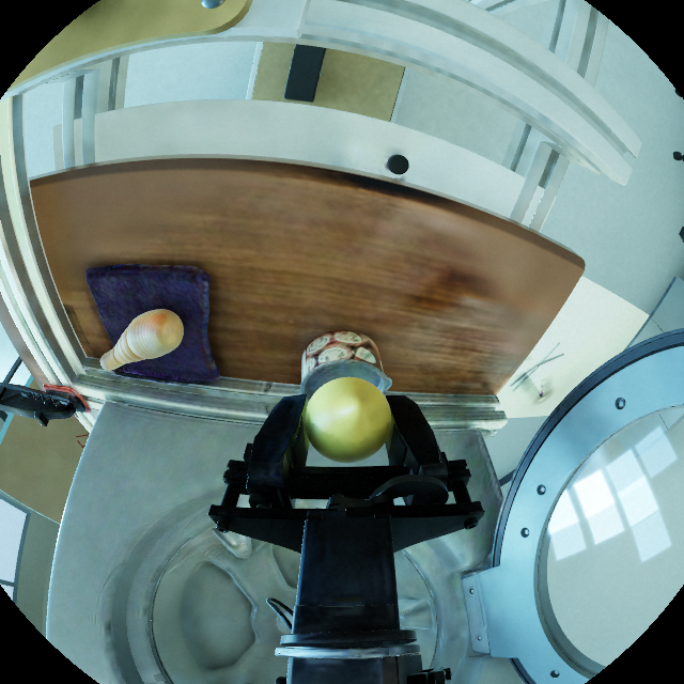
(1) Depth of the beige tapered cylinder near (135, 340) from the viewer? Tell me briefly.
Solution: Somewhere near 155 millimetres.
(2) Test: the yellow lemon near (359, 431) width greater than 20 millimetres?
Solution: Yes.
